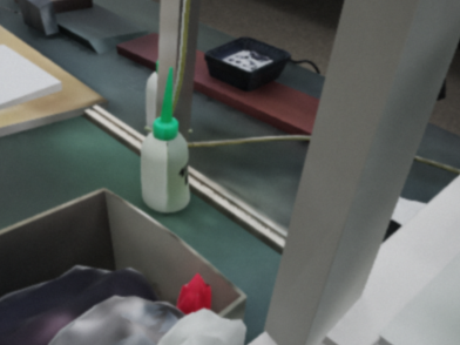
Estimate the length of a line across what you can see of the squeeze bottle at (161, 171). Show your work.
True size ≈ 5.6 cm
Opposite edges: (141, 172), (187, 170)
Apparent size = √((187 − 141)² + (172 − 170)²) = 46 px
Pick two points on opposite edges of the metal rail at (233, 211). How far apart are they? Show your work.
True size ≈ 2.9 cm
Opposite edges: (228, 219), (241, 200)
Apparent size = √((241 − 228)² + (219 − 200)²) = 23 px
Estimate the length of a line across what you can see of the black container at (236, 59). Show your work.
True size ≈ 12.6 cm
Opposite edges: (210, 50), (279, 76)
Apparent size = √((279 − 210)² + (76 − 50)²) = 74 px
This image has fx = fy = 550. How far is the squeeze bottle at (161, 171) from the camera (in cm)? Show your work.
Distance = focal length × true size / apparent size = 550 × 5.6 / 46 = 67.0 cm
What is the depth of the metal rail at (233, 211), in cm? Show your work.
Distance = focal length × true size / apparent size = 550 × 2.9 / 23 = 69.3 cm
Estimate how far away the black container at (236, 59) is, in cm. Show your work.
Distance = focal length × true size / apparent size = 550 × 12.6 / 74 = 93.6 cm
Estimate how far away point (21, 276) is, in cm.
49.6
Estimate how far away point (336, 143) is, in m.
0.247
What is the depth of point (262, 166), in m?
0.775
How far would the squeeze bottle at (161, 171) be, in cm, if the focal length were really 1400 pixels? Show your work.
Distance = focal length × true size / apparent size = 1400 × 5.6 / 46 = 170.4 cm
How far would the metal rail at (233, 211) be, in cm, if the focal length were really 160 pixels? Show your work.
Distance = focal length × true size / apparent size = 160 × 2.9 / 23 = 20.2 cm
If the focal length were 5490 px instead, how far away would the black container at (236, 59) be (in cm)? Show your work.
Distance = focal length × true size / apparent size = 5490 × 12.6 / 74 = 934.8 cm
